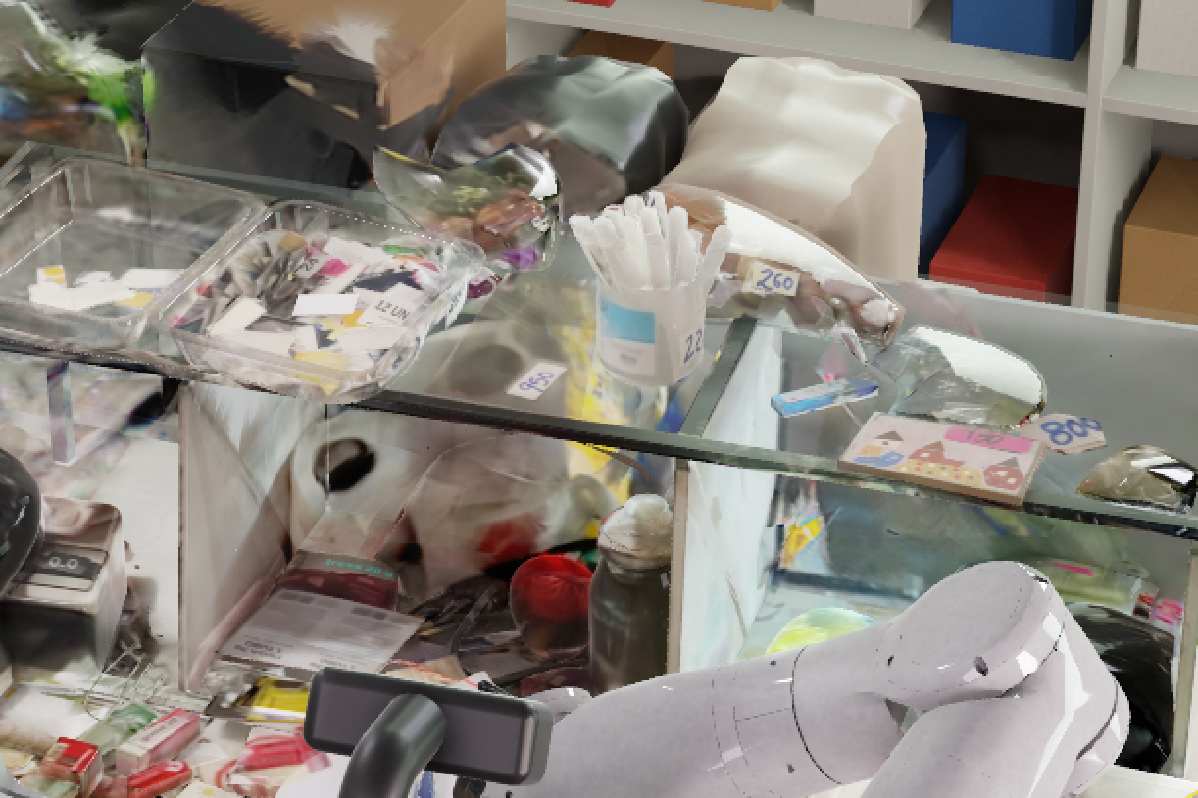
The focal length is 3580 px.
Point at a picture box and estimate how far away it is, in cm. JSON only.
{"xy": [997, 459], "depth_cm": 242.9}
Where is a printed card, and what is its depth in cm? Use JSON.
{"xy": [367, 630], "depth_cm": 274.1}
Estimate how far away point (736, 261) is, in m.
2.62
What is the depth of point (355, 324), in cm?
257.1
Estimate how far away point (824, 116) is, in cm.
292.3
